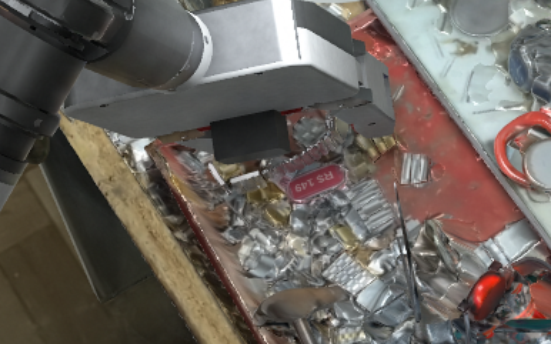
Input: Looking at this photo, is the spot at [183, 37] or the curved band at [473, 307] farther from where the picture was taken?
Output: curved band at [473, 307]
Input: What is the distance between the camera and the small hammer at [283, 307] in m? Number only.
Output: 1.30
Input: Tell me how far into the scene the spot at [310, 270] sits, measured from the camera. Give it in m. Number only.
Output: 1.34
